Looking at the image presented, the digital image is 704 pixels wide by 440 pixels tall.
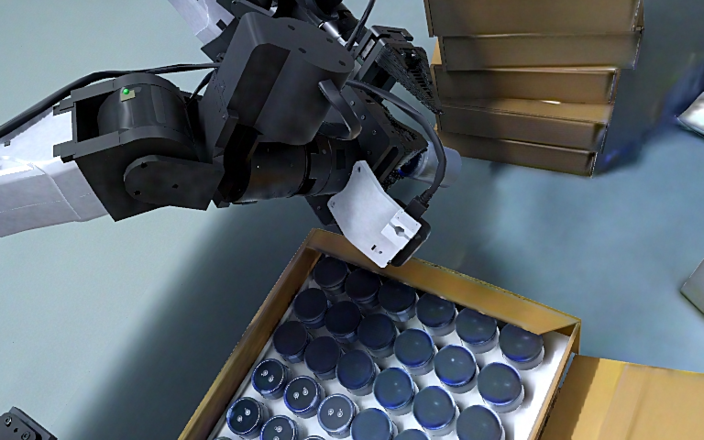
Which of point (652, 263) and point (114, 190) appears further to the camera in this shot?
point (652, 263)

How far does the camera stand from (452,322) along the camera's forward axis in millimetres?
597

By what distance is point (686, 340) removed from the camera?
0.933 meters

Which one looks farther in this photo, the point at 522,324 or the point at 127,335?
the point at 127,335

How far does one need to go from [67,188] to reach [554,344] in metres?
0.446

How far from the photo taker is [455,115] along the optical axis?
42.90 inches

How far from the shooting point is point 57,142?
0.344 metres

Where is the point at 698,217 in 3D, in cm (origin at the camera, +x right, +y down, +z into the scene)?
(59.9, -0.4, 102.5)

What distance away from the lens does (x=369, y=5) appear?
0.541 meters

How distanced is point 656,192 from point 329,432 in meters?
0.798

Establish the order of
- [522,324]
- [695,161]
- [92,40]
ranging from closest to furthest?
[522,324], [695,161], [92,40]

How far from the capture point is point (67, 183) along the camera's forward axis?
34.4 centimetres

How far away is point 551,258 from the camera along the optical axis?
1.053 m

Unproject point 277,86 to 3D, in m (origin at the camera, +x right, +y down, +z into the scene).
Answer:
(-0.045, -0.080, 0.357)

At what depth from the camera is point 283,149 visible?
0.406 meters

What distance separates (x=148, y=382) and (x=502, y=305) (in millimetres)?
805

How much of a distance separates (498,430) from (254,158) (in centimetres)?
32.2

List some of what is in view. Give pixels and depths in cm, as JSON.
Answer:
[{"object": "brown cardboard box", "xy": [192, 431], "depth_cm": 59.9}, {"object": "carton", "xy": [460, 141], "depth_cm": 116.3}]
